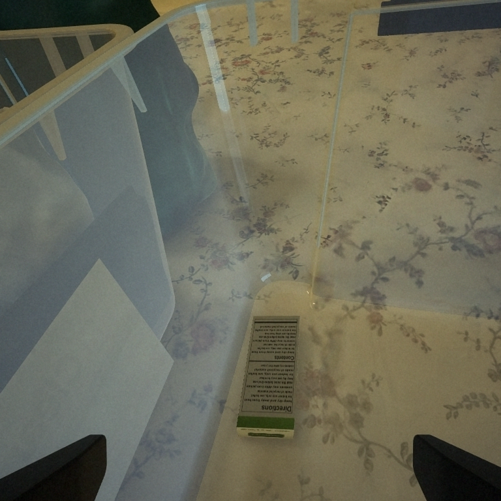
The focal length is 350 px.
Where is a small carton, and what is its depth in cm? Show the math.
Pixel: (261, 419)
Endpoints: (264, 437), (270, 315)
Size in pixels = sqrt((270 - 264)**2 + (437 - 315)**2) = 122 px
Actual size ~ 10.4 cm
Depth = focal length * actual size / size in pixels = 350 * 10.4 / 122 = 29.8 cm
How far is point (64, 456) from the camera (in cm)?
7.9
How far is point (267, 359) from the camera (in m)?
0.31
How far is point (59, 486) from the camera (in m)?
0.07
